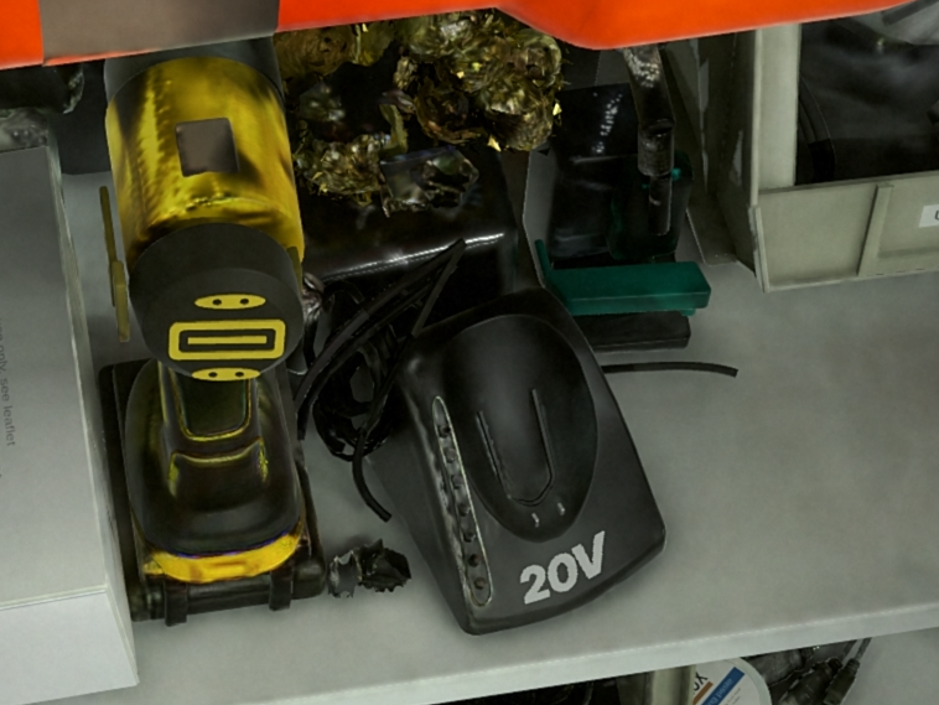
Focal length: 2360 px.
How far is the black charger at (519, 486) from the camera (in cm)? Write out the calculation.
Actual size ≈ 11.7 cm
Edge pixels: (437, 322), (580, 607)
Apparent size = √((580 − 437)² + (607 − 322)²) = 319 px
Distance = focal length × actual size / apparent size = 2360 × 11.7 / 319 = 86.6 cm
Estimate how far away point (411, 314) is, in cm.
91.1
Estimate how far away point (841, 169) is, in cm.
94.7
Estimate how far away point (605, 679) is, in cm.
116.4
